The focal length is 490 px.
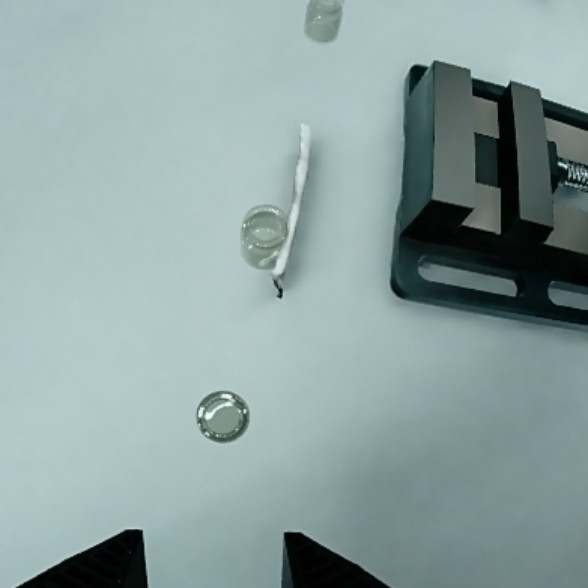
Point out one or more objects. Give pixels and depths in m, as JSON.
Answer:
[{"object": "bench vise", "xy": [450, 197], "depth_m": 0.196}, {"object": "clear glass vial", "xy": [274, 229], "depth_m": 0.229}]

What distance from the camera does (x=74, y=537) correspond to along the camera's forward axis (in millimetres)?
190

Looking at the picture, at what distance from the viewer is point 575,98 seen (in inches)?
10.94

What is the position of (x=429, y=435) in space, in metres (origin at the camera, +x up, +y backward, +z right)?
(-0.066, -0.218, 0.063)

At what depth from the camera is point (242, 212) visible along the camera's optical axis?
23.5 centimetres

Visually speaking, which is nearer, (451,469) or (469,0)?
(451,469)

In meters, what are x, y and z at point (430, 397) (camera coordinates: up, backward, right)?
(-0.049, -0.222, 0.064)

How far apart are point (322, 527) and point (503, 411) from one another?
10.0cm

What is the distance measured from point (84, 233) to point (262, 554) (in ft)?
0.562

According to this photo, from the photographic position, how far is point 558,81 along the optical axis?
11.01 inches

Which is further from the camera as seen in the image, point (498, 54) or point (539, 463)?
point (498, 54)

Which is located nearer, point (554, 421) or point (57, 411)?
point (57, 411)

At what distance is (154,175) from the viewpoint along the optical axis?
0.235 metres

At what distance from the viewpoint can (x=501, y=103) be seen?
0.229 metres

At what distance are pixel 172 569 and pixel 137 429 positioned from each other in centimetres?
6.6

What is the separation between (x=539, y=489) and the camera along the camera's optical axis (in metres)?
0.215

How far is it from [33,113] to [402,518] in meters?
0.283

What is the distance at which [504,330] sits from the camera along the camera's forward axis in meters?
0.233
